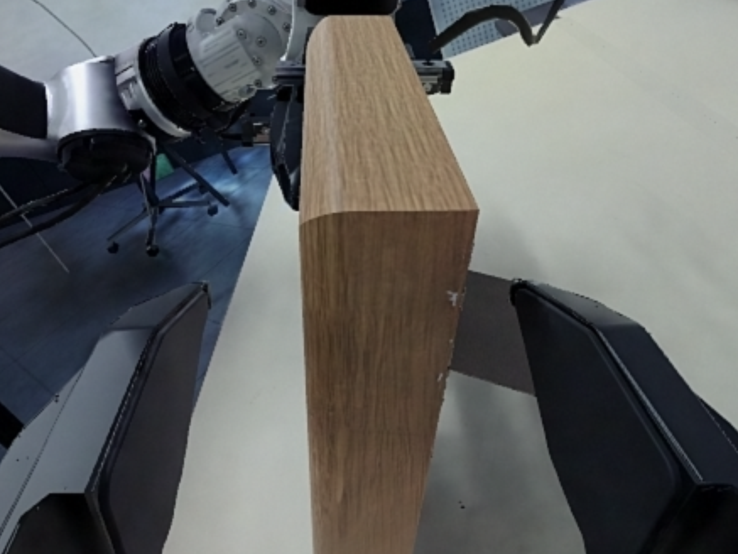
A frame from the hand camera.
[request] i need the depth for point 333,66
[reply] ~13.2 cm
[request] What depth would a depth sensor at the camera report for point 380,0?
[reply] ~22.5 cm
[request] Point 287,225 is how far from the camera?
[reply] ~52.7 cm
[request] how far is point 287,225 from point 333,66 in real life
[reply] ~40.2 cm
